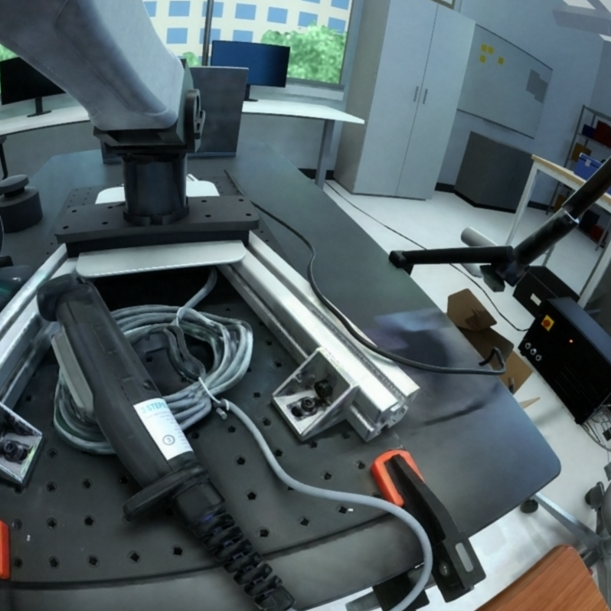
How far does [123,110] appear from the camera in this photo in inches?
7.11

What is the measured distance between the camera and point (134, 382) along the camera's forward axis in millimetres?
192

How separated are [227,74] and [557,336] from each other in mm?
1673

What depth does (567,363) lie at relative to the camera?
1.36 m

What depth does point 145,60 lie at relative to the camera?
0.15m

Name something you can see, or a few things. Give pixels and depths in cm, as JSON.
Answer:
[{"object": "enabling switch", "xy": [112, 393], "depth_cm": 18.1}]

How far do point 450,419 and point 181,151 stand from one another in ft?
1.06

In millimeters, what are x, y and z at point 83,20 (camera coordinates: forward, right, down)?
(83, -77, -104)

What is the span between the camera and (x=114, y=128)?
0.21 metres

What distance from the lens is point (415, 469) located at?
0.21 m

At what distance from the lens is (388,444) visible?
24.1 cm

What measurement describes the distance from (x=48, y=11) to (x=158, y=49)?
0.391 feet

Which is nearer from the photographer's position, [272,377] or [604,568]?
[272,377]

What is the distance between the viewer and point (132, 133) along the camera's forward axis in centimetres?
23.8

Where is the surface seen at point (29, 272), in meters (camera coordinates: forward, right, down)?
(0.254, -0.244, -0.032)

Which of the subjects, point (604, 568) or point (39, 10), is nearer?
point (39, 10)

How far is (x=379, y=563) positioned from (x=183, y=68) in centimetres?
36.0

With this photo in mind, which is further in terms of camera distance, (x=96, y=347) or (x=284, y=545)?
(x=96, y=347)
